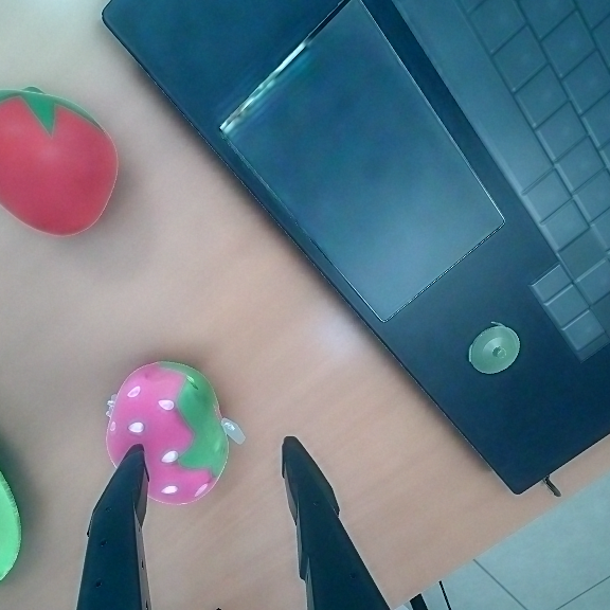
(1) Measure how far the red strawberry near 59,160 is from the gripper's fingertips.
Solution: roughly 126 millimetres
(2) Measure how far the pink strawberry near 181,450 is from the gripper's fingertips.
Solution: roughly 49 millimetres
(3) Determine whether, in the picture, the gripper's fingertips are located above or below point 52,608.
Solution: above
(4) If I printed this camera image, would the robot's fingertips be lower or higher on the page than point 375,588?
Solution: higher
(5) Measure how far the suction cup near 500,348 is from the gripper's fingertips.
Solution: roughly 143 millimetres
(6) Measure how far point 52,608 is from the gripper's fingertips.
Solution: roughly 249 millimetres
